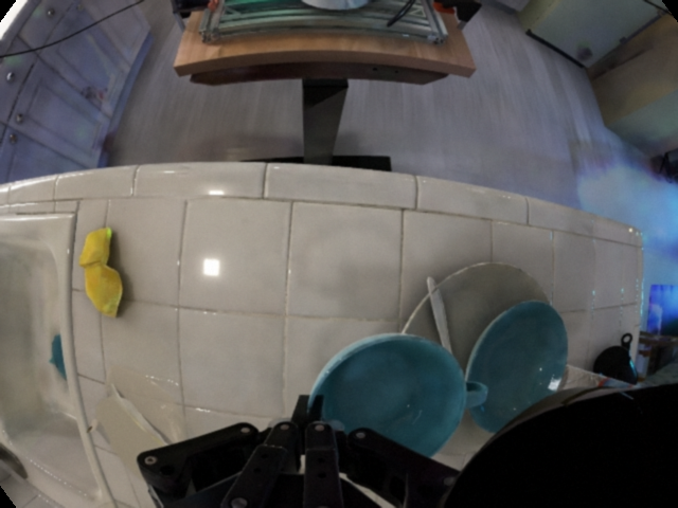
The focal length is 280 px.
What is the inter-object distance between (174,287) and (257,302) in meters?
0.091

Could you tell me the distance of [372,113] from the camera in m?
1.254

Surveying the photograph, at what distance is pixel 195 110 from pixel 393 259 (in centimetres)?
138.5

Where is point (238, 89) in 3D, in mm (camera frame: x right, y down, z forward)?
(-504, -829, 1197)

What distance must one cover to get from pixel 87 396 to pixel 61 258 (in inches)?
7.03

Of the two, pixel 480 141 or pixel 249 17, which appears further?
pixel 480 141

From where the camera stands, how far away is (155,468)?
67 millimetres

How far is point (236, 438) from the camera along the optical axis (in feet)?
0.331

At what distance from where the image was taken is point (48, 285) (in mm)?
400

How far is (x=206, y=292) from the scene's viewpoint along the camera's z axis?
256 millimetres

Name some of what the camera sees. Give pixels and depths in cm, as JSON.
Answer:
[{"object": "cabinet door", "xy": [60, 119], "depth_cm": 66.6}, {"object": "white utensil", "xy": [439, 304], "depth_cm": 24.7}]

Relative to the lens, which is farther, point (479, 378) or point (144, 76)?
point (144, 76)

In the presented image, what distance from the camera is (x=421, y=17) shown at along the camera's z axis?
16.07 inches

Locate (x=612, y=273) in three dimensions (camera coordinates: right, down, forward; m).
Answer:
(0.460, 0.033, 0.316)

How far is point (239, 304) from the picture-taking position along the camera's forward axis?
0.259m

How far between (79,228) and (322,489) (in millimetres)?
372

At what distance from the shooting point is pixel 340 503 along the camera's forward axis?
6.2cm

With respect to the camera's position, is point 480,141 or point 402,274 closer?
point 402,274
